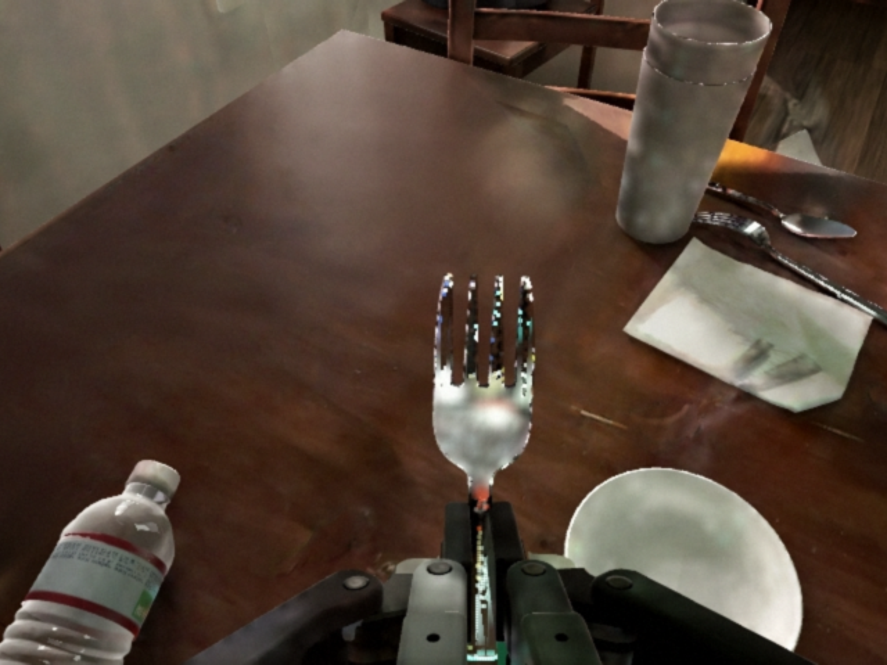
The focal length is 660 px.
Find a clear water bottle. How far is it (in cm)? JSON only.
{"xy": [121, 532], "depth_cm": 37.9}
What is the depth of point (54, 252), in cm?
62.8
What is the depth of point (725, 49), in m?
0.483
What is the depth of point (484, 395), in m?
0.181
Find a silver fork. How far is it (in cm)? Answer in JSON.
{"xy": [488, 434], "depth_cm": 18.4}
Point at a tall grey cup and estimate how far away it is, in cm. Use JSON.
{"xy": [699, 125], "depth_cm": 53.1}
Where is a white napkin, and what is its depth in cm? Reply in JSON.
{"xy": [728, 312], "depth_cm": 57.2}
